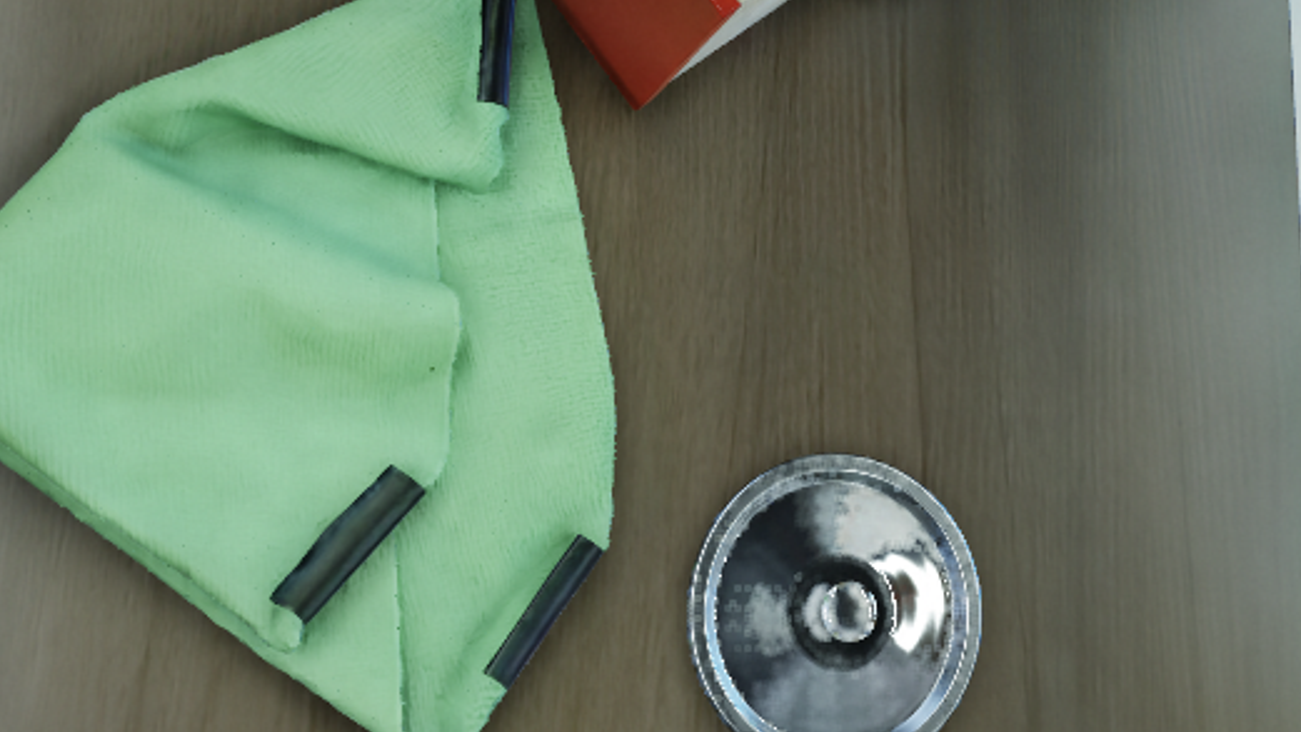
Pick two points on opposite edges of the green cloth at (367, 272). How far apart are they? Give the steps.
Real size ≈ 19.3 cm
Edges: (147, 566), (541, 41)
Apparent size = √((541 - 147)² + (566 - 41)²) = 656 px
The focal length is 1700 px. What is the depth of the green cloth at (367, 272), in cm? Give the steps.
Depth = focal length · real size / apparent size = 1700 · 19.3 / 656 = 50.0 cm
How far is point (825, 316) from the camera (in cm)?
55.8
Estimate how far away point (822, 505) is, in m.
0.541
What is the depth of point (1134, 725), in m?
0.566
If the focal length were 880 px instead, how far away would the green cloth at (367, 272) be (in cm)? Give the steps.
Depth = focal length · real size / apparent size = 880 · 19.3 / 656 = 25.9 cm
